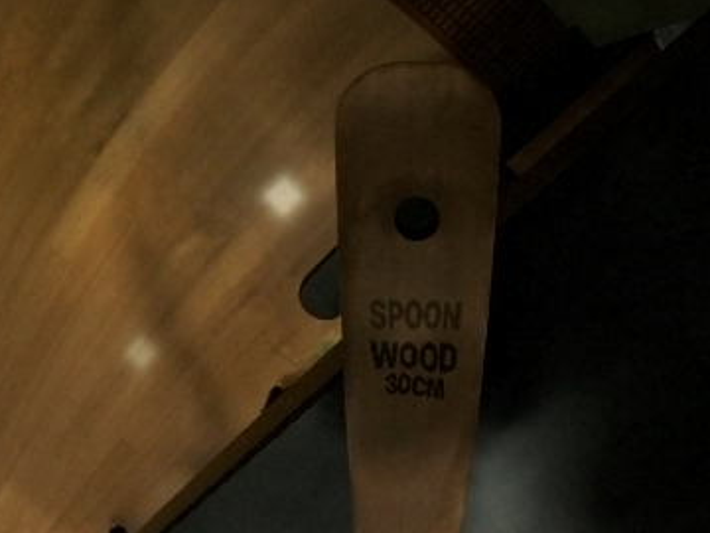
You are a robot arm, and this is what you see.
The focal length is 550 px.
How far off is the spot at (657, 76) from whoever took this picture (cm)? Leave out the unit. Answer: 7.4
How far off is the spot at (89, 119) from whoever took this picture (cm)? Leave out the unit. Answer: 80.4
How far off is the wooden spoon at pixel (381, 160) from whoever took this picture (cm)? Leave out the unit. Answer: 7.0
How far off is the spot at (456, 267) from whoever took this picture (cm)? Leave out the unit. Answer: 7.5
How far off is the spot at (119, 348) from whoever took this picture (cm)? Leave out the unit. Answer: 95.2
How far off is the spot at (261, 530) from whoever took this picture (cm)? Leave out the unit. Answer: 10.6
